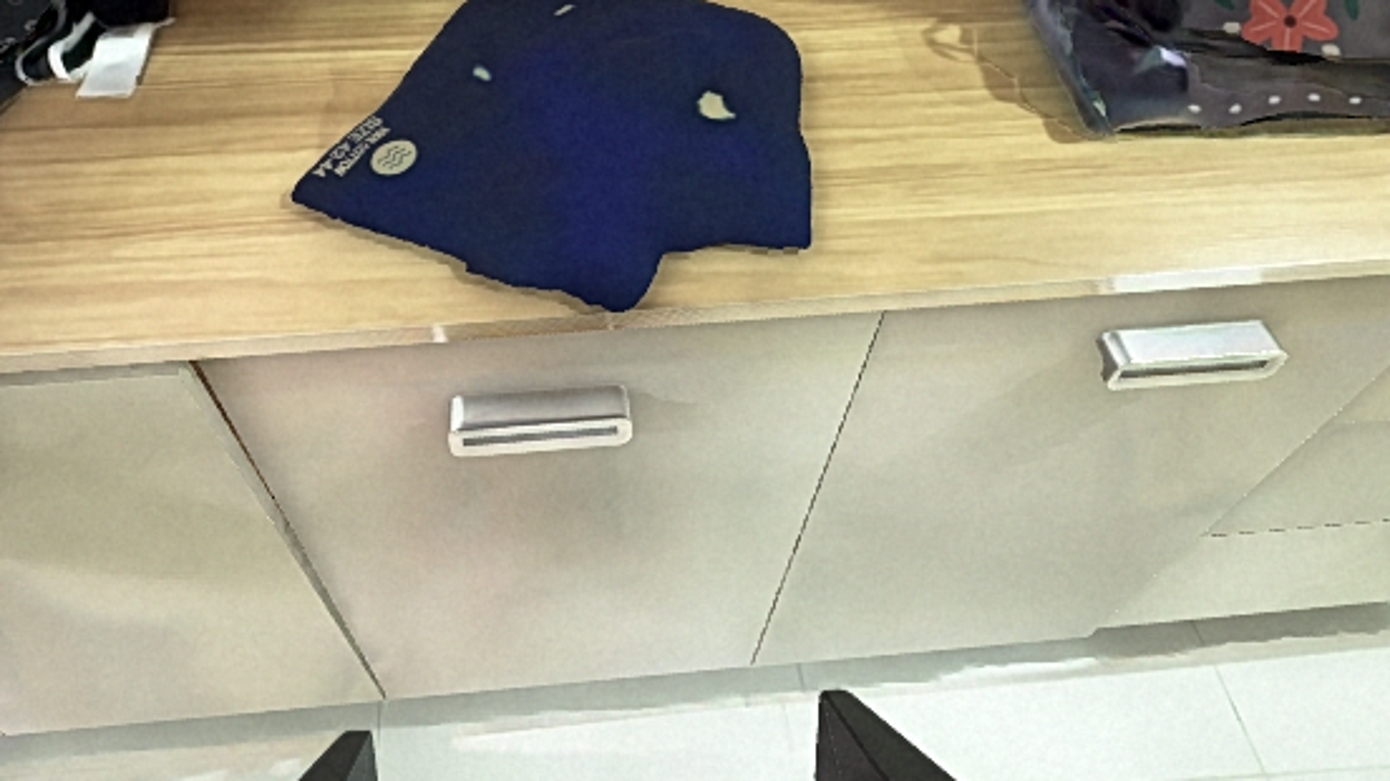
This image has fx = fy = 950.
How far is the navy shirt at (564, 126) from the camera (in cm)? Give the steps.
Physical size ≈ 26.9 cm
Endpoints: (402, 79), (810, 199)
Size in the image = √((810 - 402)² + (199 - 79)²) = 425 px
Distance = focal length · physical size / size in the image = 950 · 26.9 / 425 = 60.1 cm
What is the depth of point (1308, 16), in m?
0.563
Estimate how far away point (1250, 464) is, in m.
0.755
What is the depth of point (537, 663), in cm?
96.5
